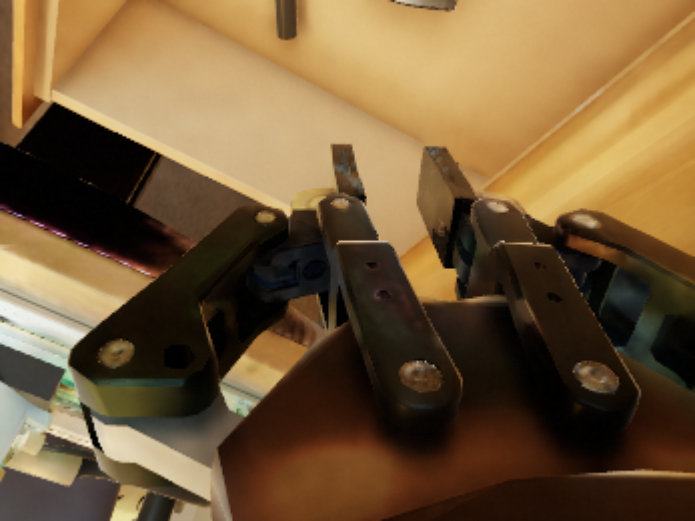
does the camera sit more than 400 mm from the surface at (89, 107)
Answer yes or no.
No.
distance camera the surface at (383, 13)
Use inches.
Approximately 12.7 in.
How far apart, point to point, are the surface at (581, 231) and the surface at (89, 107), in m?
Approximately 0.255 m.
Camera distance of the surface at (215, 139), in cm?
Approximately 30.6 cm.
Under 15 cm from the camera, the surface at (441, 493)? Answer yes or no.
Yes.
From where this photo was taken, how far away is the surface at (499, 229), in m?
Approximately 0.123 m.
